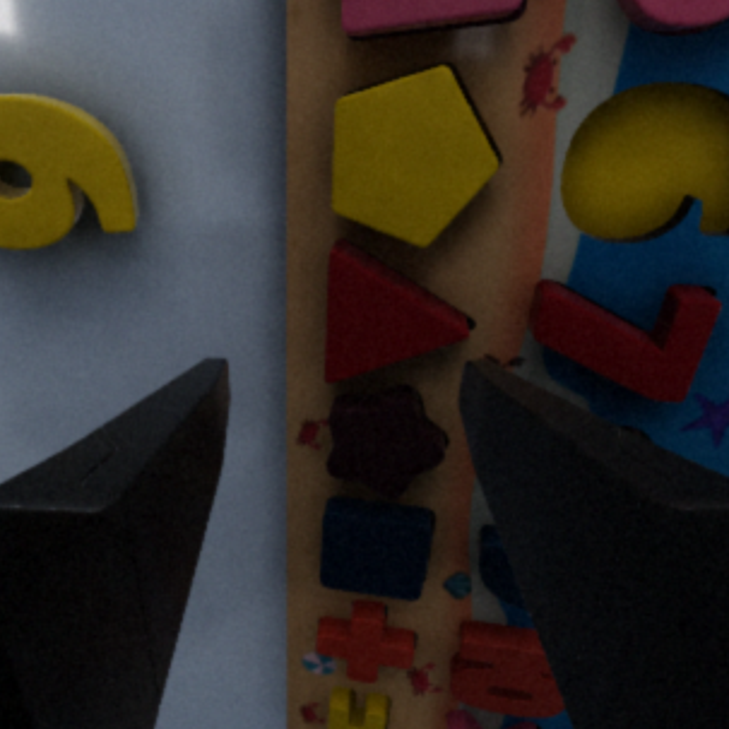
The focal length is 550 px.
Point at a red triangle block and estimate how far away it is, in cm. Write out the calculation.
Pixel: (369, 333)
Endpoints: (327, 311), (459, 311)
Size in pixels = 459 - 327 = 132 px
Actual size ~ 3.3 cm
Depth = focal length * actual size / size in pixels = 550 * 3.3 / 132 = 13.8 cm
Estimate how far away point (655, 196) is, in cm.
12.0
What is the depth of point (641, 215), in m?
0.12
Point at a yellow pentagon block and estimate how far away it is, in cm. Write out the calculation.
Pixel: (388, 133)
Endpoints: (382, 84), (433, 241)
Size in pixels = sqrt((433 - 382)**2 + (241 - 84)**2) = 165 px
Actual size ~ 3.3 cm
Depth = focal length * actual size / size in pixels = 550 * 3.3 / 165 = 11.0 cm
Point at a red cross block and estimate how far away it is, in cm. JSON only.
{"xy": [366, 621], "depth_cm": 17.8}
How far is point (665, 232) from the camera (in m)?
0.12
